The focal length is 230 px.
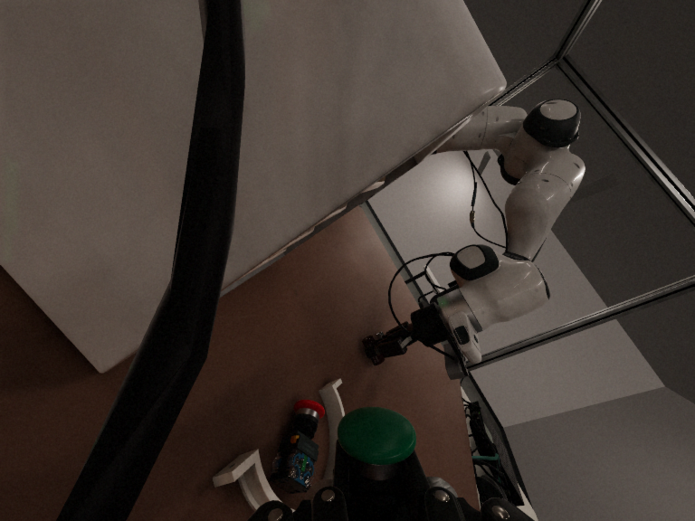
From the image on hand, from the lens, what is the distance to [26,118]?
0.352ft

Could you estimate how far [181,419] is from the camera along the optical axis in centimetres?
20.1

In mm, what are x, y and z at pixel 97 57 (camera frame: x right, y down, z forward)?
(-97, -79, 90)

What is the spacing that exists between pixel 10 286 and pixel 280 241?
0.719ft

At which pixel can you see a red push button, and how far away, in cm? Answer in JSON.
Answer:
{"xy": [301, 473], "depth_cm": 23.1}

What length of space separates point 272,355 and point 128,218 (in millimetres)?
253

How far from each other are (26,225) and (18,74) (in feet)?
0.26

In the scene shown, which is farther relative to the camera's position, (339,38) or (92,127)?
(92,127)

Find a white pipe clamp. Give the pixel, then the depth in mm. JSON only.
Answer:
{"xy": [261, 493], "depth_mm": 206}

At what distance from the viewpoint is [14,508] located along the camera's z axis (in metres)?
0.12

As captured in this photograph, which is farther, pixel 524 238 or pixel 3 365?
pixel 524 238

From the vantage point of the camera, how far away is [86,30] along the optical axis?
3.44 inches

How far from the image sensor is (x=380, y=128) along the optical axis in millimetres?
75

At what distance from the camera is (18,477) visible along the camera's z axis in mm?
129

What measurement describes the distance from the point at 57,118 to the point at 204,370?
0.724 feet

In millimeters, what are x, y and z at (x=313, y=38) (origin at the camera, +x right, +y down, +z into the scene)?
(-11, -69, 71)

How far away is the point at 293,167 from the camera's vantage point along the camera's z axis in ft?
0.28

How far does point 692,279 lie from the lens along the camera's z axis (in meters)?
0.94

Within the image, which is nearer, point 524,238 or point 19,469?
point 19,469
